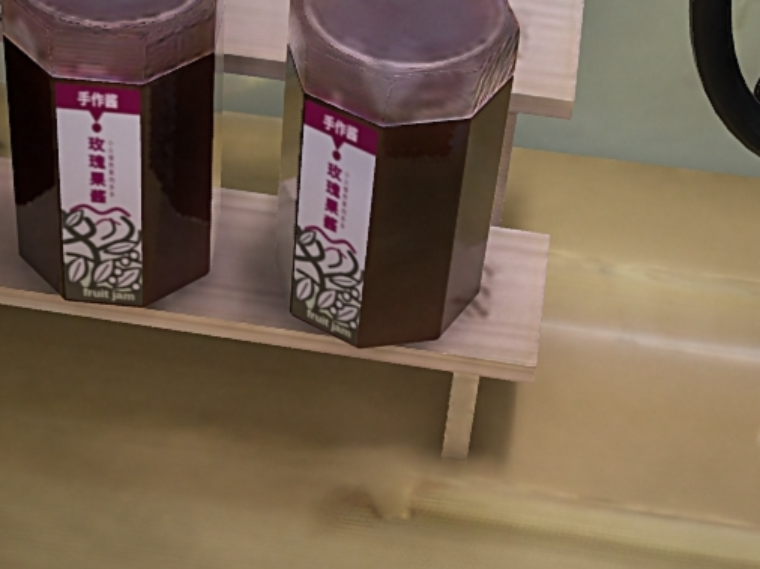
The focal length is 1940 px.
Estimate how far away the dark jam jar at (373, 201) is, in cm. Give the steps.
Actual size ≈ 6.9 cm
Endpoints: (279, 188), (490, 219)
Size in the image = √((490 - 279)² + (219 - 188)²) = 213 px
Depth = focal length × actual size / size in the image = 1940 × 6.9 / 213 = 62.8 cm
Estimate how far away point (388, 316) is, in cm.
63.0
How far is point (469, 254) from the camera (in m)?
0.63
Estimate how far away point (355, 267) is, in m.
0.62
